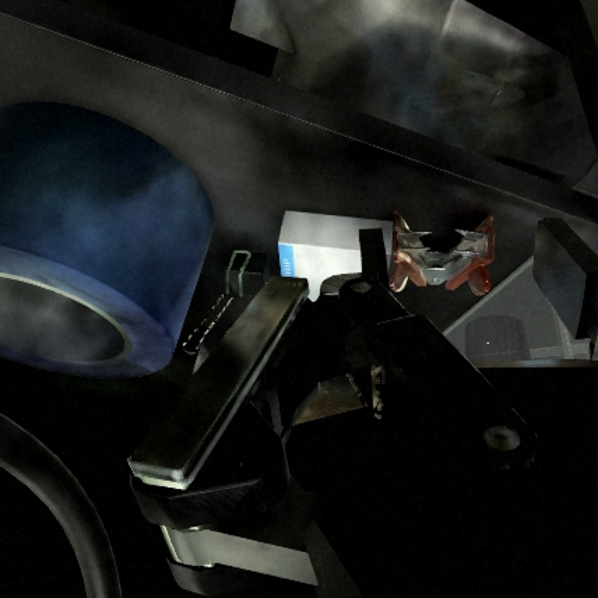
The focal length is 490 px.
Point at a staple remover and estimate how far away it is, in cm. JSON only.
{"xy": [464, 263], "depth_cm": 22.4}
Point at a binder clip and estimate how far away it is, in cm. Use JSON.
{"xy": [248, 267], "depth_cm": 26.6}
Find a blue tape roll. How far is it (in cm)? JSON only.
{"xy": [116, 242], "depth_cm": 18.1}
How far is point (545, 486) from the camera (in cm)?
7.3
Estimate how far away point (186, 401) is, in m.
0.08
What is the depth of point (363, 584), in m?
0.06
